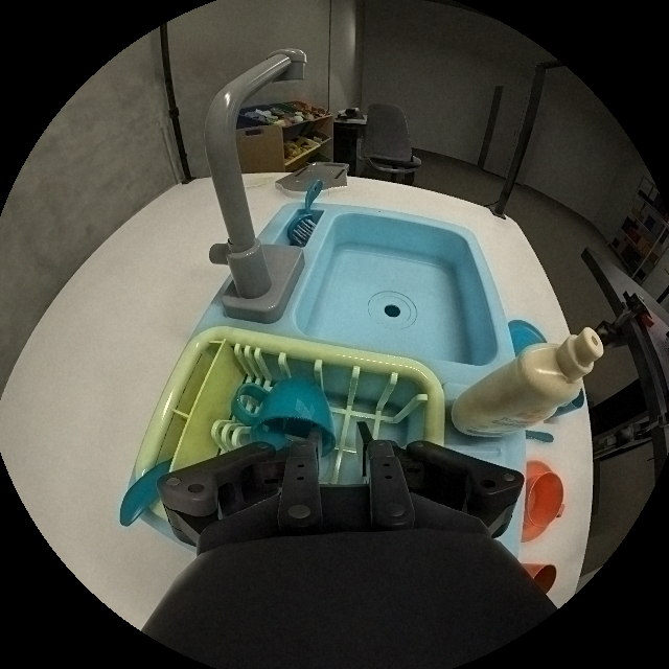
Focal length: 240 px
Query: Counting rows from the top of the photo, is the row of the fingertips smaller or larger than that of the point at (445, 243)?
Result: Larger
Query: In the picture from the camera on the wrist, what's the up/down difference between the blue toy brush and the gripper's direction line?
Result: Up: 8.1 inches
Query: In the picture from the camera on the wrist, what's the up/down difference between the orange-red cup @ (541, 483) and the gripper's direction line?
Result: Down: 3.7 inches
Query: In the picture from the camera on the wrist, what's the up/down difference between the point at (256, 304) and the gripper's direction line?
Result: Up: 3.6 inches
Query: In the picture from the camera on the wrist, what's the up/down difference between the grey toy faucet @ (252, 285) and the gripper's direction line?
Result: Up: 4.1 inches
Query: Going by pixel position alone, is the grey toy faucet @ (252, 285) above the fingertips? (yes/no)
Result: Yes
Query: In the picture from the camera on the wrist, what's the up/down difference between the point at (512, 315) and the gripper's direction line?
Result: Up: 4.2 inches
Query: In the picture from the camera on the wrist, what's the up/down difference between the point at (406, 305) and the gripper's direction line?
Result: Up: 4.2 inches
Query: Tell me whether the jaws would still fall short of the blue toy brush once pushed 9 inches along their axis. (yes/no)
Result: No
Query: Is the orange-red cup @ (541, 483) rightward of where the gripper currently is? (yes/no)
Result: Yes
